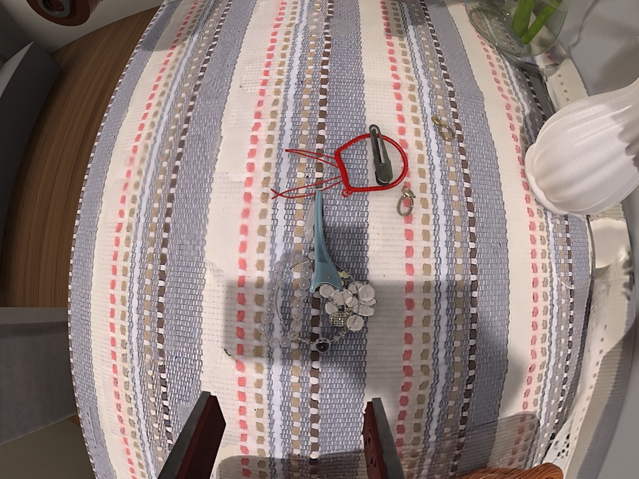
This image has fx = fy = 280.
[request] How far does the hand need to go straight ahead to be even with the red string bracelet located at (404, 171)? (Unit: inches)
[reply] 5.5 in
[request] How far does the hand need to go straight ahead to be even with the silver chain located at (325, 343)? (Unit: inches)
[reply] 3.0 in
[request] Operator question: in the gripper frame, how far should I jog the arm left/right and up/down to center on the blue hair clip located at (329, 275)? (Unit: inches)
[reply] 0.7 in to the right / 1.1 in up
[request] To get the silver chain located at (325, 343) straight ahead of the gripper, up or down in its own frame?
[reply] down
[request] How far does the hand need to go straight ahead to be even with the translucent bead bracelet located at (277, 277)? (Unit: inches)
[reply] 4.0 in
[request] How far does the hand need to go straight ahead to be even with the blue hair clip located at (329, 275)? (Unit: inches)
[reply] 3.5 in
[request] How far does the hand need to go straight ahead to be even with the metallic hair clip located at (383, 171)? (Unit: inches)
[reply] 5.0 in
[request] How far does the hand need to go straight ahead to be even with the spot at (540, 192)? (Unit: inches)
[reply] 5.0 in
